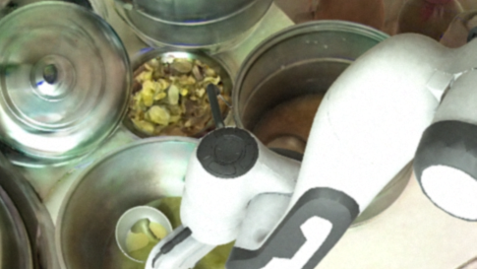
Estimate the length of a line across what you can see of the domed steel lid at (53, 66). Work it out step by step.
Real span ≈ 25.2 cm
Endpoints: (53, 0), (53, 159)
Apparent span = 159 - 0 = 159 px
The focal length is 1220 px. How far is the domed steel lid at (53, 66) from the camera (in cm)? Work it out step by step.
Distance = focal length * real span / apparent span = 1220 * 25.2 / 159 = 193.4 cm
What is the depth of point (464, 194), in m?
1.05
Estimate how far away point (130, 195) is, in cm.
188.4
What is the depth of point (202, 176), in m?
1.40
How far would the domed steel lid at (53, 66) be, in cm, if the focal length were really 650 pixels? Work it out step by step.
Distance = focal length * real span / apparent span = 650 * 25.2 / 159 = 103.0 cm
